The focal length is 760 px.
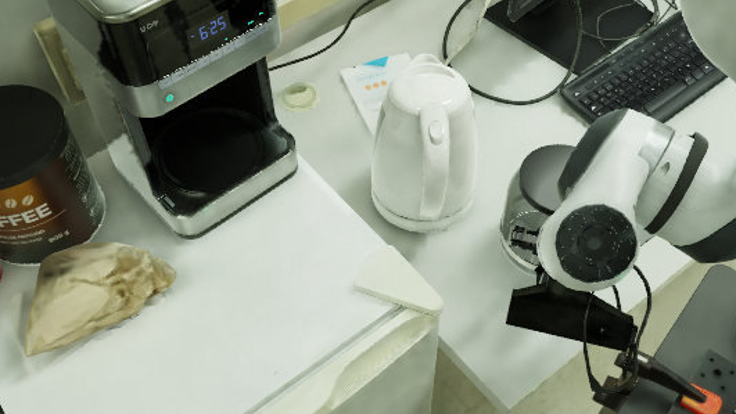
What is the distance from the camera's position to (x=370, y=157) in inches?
49.46

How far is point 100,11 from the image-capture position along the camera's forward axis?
2.363 ft

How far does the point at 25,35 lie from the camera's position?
0.975 meters

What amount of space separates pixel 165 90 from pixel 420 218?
0.456 m

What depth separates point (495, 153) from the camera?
125.8 cm

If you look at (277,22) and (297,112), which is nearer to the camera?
(277,22)

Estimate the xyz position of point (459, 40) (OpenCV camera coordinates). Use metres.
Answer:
(0.173, -0.315, 1.430)

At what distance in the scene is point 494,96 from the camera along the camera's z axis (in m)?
1.328

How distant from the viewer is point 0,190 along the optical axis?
86.0cm

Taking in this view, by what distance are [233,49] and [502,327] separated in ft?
1.743

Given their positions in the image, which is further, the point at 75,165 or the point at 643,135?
the point at 75,165

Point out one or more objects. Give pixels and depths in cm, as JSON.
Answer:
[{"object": "brown paper bag", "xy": [90, 281], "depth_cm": 88.6}, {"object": "white kettle", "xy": [434, 143], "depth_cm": 97.3}]

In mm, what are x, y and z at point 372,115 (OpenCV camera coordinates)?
(7, -158, 1304)

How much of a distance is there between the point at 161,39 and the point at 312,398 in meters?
0.425

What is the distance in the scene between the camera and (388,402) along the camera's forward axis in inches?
39.45

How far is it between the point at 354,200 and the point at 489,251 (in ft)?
0.750

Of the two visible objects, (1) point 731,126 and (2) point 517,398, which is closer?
(2) point 517,398

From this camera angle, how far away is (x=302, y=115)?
1.316 metres
